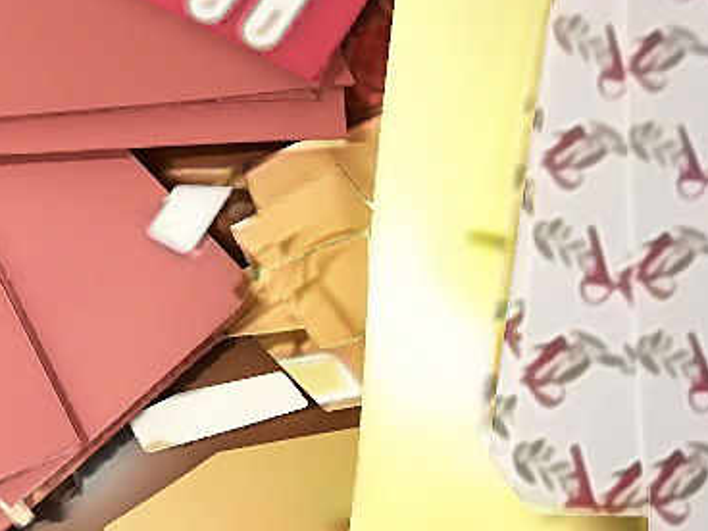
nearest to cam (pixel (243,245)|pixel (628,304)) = pixel (628,304)
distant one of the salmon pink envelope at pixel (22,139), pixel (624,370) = salmon pink envelope at pixel (22,139)
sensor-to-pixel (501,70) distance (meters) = 0.198
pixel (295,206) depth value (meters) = 0.254
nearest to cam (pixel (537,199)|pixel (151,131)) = pixel (537,199)
